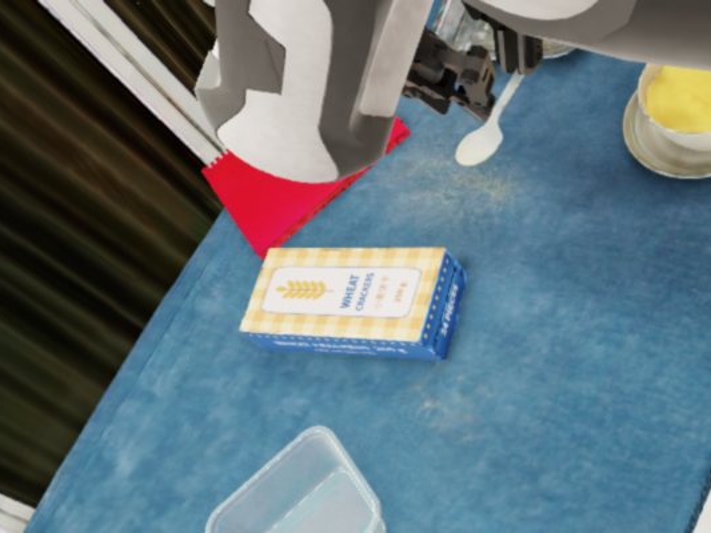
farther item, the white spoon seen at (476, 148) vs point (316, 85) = white spoon seen at (476, 148)
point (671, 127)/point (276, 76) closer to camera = point (276, 76)
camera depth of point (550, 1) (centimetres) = 10.2
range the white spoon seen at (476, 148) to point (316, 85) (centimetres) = 41.7
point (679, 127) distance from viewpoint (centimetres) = 81.8
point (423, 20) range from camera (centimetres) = 47.5
